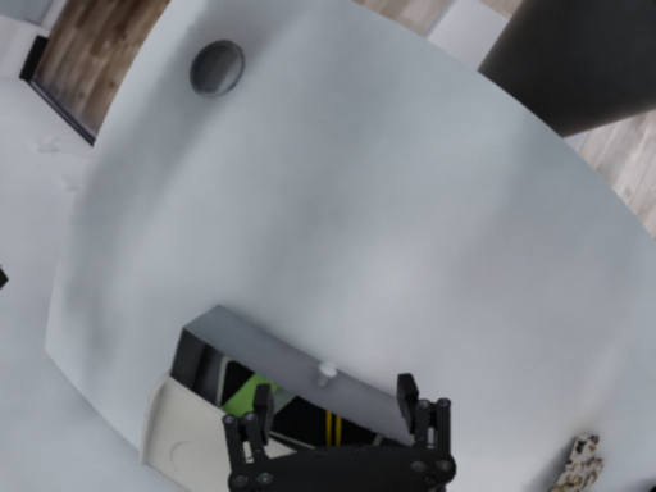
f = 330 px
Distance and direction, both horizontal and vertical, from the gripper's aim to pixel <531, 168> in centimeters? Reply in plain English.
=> You'd go 16.1 centimeters to the right and 12.4 centimeters up.
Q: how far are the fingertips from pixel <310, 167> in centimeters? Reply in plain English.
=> Around 17.1 centimeters, I'd say.
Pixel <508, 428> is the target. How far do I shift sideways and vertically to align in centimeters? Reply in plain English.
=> Adjust 17.5 centimeters to the right and 11.7 centimeters down.
